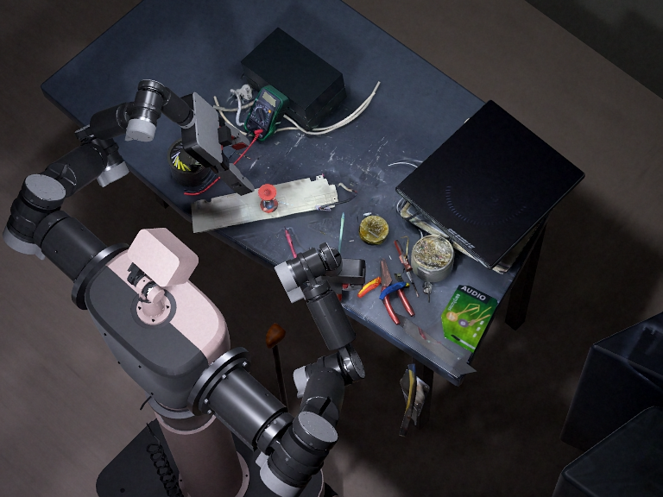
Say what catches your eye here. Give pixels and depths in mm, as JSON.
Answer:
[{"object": "cream cylinder", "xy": [426, 253], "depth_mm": 3429}, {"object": "black box", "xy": [308, 101], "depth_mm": 3539}, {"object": "white casing", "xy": [229, 209], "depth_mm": 3538}, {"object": "solder wire spool", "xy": [268, 205], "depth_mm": 3517}, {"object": "black induction cooktop", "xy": [503, 182], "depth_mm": 3432}]

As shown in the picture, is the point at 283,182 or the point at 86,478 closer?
the point at 283,182

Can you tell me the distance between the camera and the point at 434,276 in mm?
3423

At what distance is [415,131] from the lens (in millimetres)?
3644

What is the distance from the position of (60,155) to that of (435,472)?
1.590 meters

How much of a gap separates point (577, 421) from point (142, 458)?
1.197 m

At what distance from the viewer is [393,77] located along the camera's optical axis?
12.202ft

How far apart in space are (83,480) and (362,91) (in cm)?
141.1

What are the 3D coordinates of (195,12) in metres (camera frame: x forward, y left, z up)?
(3.829, 0.362, 0.629)

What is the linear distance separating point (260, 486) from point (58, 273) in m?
1.045

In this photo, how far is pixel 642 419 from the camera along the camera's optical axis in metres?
3.510

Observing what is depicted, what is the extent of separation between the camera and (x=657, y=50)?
450.3cm

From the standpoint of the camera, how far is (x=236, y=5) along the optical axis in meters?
3.835

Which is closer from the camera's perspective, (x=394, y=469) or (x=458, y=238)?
(x=458, y=238)

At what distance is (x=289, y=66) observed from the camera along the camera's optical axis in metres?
3.586

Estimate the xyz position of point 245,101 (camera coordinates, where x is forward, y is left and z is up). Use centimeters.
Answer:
(369.9, 22.1, 37.9)

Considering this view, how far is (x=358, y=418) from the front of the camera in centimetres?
421.4

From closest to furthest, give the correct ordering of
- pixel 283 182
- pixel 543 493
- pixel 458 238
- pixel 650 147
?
pixel 458 238 < pixel 283 182 < pixel 543 493 < pixel 650 147
